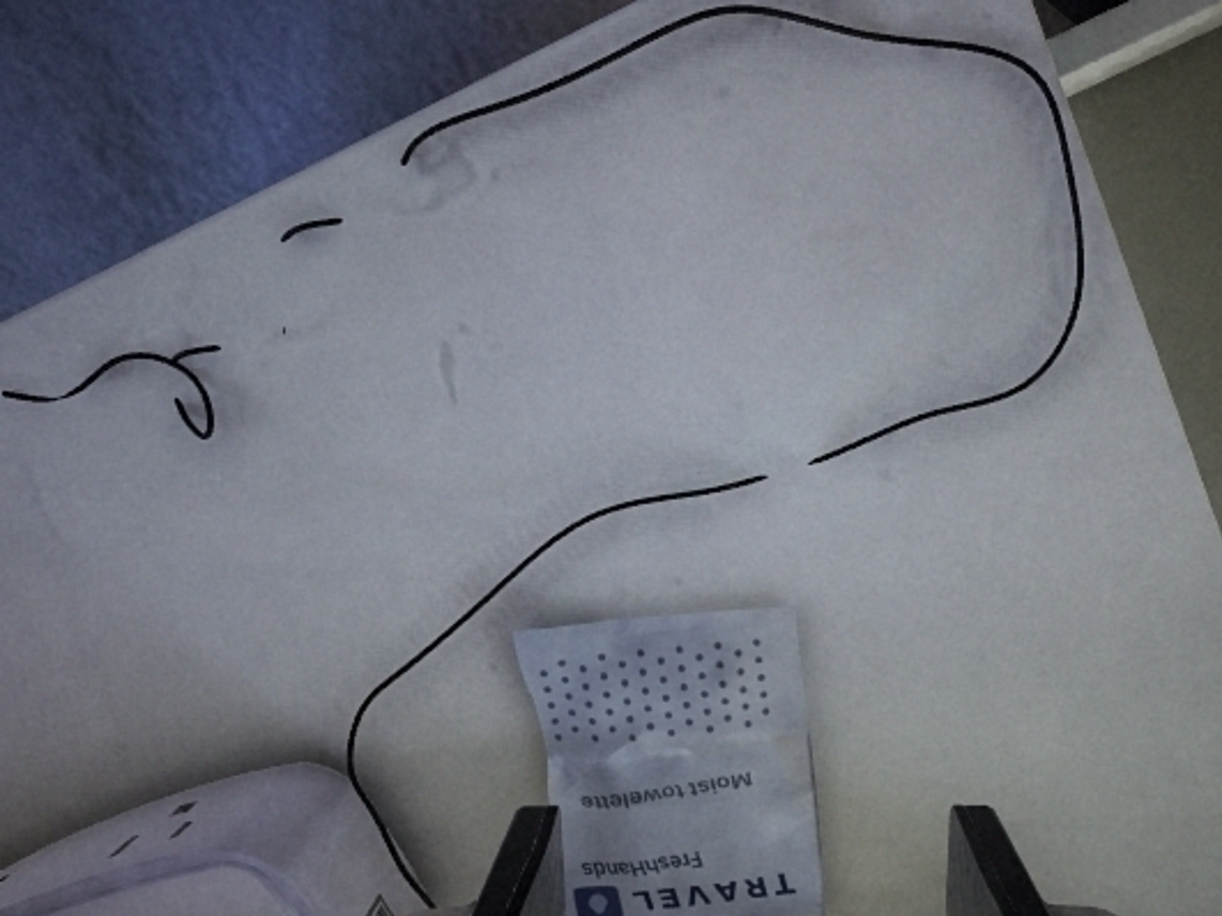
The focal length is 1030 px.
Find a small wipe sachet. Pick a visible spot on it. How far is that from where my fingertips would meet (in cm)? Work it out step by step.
Where the fingertips would meet: pixel (752, 838), depth ~ 17.9 cm
Small wipe sachet: pixel (680, 735), depth ~ 22.4 cm
Ahead = object depth - fingertip depth = 22.4 - 17.9 = 4.5 cm
Right of the fingertips ~ -1.5 cm
Down from the fingertips ~ -1.0 cm
Straight-line distance = sqrt(ahead**2 + right**2 + down**2) = sqrt(4.5**2 + (-1.5)**2 + (-1.0)**2) = 4.8 cm
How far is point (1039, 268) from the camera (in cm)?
20.7
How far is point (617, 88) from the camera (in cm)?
19.8
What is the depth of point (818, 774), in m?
0.232
